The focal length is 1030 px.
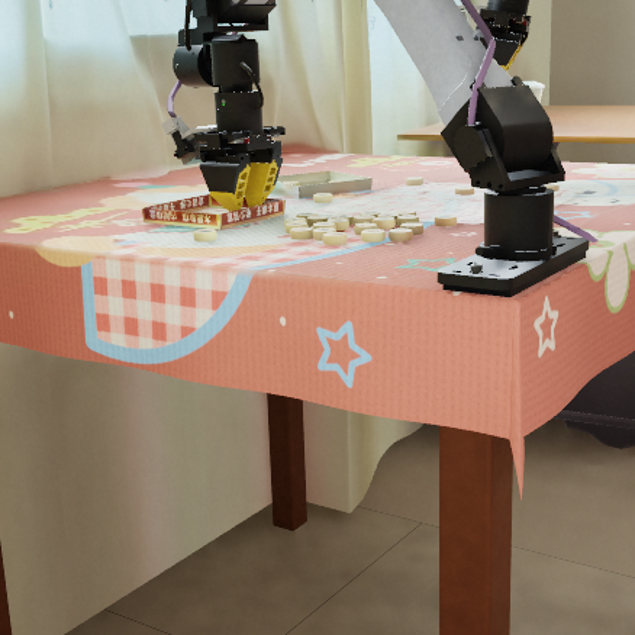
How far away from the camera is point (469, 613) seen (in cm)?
100.2

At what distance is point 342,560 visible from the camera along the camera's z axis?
2.04 m

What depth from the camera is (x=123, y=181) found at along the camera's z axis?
5.504 feet

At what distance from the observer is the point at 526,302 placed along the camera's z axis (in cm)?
86.8

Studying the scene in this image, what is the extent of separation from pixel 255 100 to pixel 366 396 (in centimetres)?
44.9

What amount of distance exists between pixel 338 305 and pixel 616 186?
669 millimetres

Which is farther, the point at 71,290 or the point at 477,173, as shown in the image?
the point at 71,290

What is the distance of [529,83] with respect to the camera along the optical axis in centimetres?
248.9

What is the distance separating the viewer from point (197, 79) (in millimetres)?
1269

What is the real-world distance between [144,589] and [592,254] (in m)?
1.25

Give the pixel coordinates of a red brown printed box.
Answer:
[165,213]

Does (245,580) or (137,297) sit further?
(245,580)

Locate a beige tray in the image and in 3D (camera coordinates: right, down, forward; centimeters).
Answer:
(361, 183), at (6.3, -19.1, 147.4)

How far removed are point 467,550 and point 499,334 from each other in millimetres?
238

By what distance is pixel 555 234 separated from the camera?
101.4 centimetres

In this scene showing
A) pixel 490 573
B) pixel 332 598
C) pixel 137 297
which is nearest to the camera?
pixel 490 573

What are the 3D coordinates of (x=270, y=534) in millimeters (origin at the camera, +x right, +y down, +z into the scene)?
(-98, 452, 2155)

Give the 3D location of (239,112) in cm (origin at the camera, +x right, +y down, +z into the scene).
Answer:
(-9.2, -24.3, 122.5)

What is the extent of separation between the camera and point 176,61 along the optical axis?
4.231ft
